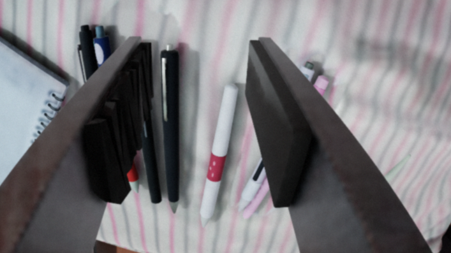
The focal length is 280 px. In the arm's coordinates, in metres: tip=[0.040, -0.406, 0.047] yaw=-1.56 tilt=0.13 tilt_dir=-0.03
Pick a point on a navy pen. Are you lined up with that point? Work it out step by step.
Navy pen: pixel (98, 42)
Spot straight below the gripper: (200, 27)
Error right in the image ~ -0.065 m
Error up in the image ~ -0.007 m
Image right, in the arm's axes = (cos(yaw), sin(yaw)) = (cos(-1.56), sin(-1.56)) = (0.011, -1.000)
Image up, in the arm's axes = (-sin(yaw), cos(yaw)) = (1.000, 0.011)
Move = error right * image right + error up * image up = -0.065 * (0.011, -1.000) + (-0.007) * (1.000, 0.011) = (-0.008, 0.065) m
Goal = tip + move = (0.040, -0.406) + (-0.008, 0.065) = (0.032, -0.341) m
Length of the move = sqrt((-0.008)**2 + 0.065**2) = 0.065 m
Lined up (within 0.02 m)? 0.065 >= 0.02, so no
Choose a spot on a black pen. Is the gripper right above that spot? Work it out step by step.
Black pen: pixel (173, 83)
Spot straight below the gripper: (200, 27)
Error right in the image ~ -0.017 m
Error up in the image ~ -0.034 m
Image right, in the arm's axes = (cos(yaw), sin(yaw)) = (cos(-1.56), sin(-1.56)) = (0.011, -1.000)
Image up, in the arm's axes = (-sin(yaw), cos(yaw)) = (1.000, 0.011)
Move = error right * image right + error up * image up = -0.017 * (0.011, -1.000) + (-0.034) * (1.000, 0.011) = (-0.034, 0.017) m
Goal = tip + move = (0.040, -0.406) + (-0.034, 0.017) = (0.006, -0.389) m
Length of the move = sqrt((-0.034)**2 + 0.017**2) = 0.038 m
Lined up (within 0.02 m)? 0.038 >= 0.02, so no
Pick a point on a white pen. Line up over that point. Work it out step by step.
White pen: pixel (207, 211)
Spot straight below the gripper: (200, 27)
Error right in the image ~ 0.006 m
Error up in the image ~ -0.147 m
Image right, in the arm's axes = (cos(yaw), sin(yaw)) = (cos(-1.56), sin(-1.56)) = (0.011, -1.000)
Image up, in the arm's axes = (-sin(yaw), cos(yaw)) = (1.000, 0.011)
Move = error right * image right + error up * image up = 0.006 * (0.011, -1.000) + (-0.147) * (1.000, 0.011) = (-0.147, -0.008) m
Goal = tip + move = (0.040, -0.406) + (-0.147, -0.008) = (-0.107, -0.414) m
Length of the move = sqrt((-0.147)**2 + (-0.008)**2) = 0.147 m
Lined up to begin with (within 0.02 m)? 0.147 >= 0.02, so no
